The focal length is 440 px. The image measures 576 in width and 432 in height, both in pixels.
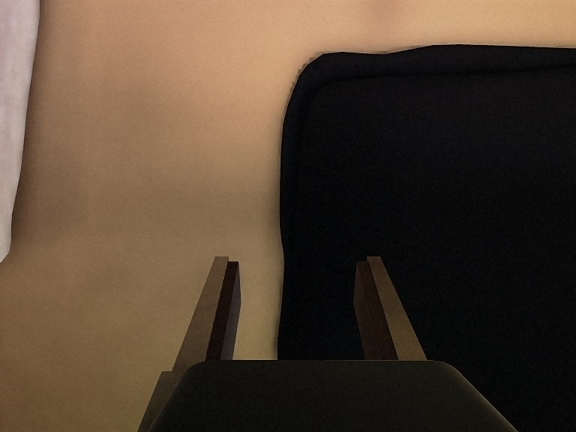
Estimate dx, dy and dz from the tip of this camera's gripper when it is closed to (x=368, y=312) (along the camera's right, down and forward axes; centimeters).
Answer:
(1.7, 0.4, -2.2)

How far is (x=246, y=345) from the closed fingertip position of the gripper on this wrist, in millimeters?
94

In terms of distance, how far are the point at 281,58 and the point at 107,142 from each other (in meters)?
0.08

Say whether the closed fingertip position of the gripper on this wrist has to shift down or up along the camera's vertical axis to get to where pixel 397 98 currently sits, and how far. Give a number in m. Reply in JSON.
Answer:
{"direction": "up", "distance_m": 0.059}

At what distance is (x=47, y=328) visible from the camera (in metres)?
0.20

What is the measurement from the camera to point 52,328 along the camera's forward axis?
8.01 inches

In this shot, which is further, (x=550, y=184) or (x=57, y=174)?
(x=57, y=174)

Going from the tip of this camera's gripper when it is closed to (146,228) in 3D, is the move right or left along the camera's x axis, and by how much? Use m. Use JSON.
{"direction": "left", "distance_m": 0.064}

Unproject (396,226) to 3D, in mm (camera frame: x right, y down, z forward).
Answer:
(41, 4, 165)

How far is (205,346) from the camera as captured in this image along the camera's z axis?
0.09 m

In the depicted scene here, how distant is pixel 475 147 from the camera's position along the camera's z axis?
15.5 centimetres

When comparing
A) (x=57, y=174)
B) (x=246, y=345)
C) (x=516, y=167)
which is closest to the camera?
(x=516, y=167)

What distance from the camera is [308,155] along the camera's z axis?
0.531 ft

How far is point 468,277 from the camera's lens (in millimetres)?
172

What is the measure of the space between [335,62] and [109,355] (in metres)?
0.17

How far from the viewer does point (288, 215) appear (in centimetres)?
18.2

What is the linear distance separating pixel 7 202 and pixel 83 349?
80 mm

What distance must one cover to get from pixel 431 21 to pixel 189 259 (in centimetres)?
13.8

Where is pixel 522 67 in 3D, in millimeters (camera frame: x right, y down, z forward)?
(85, -54, 159)

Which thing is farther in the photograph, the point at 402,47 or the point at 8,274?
the point at 8,274

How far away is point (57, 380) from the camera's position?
0.21 metres

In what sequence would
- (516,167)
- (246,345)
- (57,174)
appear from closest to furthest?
1. (516,167)
2. (57,174)
3. (246,345)

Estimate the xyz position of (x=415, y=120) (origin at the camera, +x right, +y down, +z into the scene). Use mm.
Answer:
(44, -33, 152)

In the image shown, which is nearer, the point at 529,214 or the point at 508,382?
the point at 529,214

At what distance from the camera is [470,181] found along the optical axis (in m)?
0.16

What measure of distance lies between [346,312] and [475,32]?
119 mm

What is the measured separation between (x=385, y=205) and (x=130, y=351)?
0.453ft
